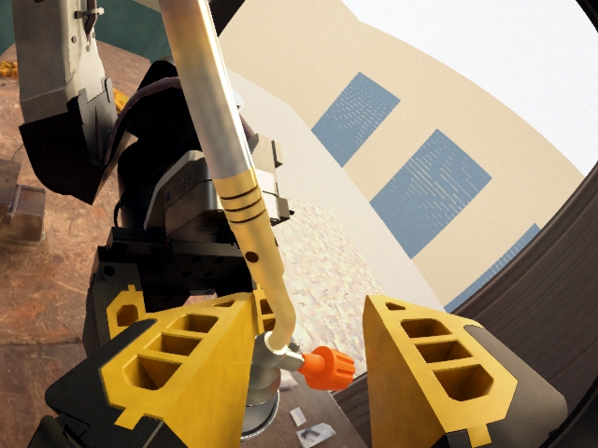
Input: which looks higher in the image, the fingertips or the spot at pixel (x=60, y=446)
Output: In the image, the fingertips appear higher than the spot at pixel (x=60, y=446).
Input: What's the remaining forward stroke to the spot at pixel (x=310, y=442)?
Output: That'd be 5.0 cm.
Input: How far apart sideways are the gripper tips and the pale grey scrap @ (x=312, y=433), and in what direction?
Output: It comes to 1.0 cm right.
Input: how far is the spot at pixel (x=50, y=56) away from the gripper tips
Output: It's 21.2 cm.
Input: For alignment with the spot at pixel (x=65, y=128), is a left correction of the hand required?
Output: yes
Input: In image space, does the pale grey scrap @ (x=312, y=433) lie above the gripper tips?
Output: No.
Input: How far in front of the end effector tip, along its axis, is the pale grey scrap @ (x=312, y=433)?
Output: Estimated 6.4 cm.
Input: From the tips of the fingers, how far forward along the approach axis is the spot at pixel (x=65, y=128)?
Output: 8.2 cm along the approach axis.
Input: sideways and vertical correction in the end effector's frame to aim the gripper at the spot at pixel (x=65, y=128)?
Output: You'd move 16.4 cm left and 5.5 cm up.
